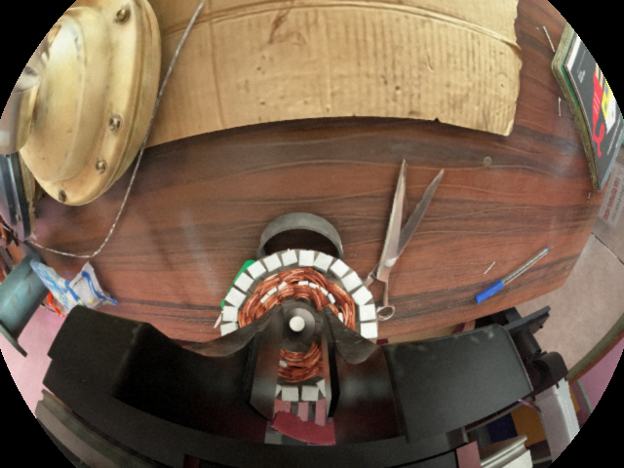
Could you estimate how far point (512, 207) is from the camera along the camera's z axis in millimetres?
174

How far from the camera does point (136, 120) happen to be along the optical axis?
0.097 metres

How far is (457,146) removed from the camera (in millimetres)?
146

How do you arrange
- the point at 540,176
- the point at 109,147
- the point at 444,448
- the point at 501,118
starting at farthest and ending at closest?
the point at 540,176
the point at 501,118
the point at 109,147
the point at 444,448

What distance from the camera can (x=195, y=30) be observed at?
0.096 metres

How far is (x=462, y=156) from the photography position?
0.150 metres

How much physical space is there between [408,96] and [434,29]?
58mm

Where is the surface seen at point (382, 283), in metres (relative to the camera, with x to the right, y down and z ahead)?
(0.072, 0.050, 0.222)

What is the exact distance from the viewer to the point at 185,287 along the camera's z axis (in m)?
0.226

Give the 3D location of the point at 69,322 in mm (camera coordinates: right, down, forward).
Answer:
(-39, 14, 20)

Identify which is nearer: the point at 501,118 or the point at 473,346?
the point at 473,346

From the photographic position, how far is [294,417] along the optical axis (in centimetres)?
61.5

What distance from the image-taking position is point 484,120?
0.128m

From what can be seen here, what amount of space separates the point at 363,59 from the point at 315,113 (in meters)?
0.049

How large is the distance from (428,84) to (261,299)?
188mm

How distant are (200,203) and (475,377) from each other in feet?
0.637
